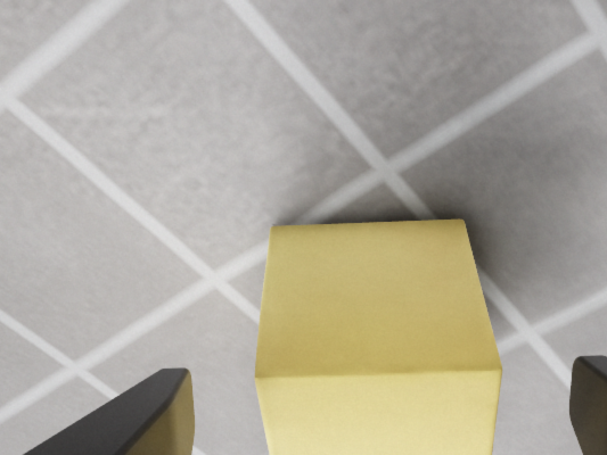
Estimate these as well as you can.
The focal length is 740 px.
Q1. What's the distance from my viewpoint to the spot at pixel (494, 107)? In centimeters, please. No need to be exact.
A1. about 11 centimeters

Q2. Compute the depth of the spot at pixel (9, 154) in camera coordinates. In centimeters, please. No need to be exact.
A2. about 12 centimeters

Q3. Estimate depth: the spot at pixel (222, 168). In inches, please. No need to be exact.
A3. about 5 inches

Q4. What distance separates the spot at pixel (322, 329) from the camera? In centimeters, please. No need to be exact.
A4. about 11 centimeters

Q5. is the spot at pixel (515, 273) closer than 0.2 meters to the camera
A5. yep

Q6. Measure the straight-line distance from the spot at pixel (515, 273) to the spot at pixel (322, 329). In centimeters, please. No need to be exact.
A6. about 5 centimeters

